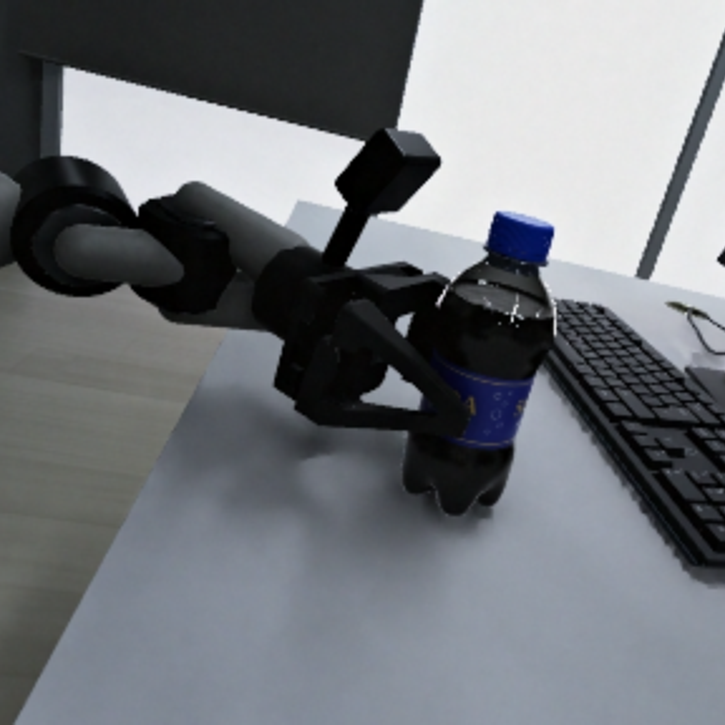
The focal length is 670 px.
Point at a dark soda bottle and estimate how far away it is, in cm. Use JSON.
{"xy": [479, 310], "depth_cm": 31.3}
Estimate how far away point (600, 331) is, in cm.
67.5
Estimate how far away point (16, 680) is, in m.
1.00
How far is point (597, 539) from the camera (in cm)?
37.2
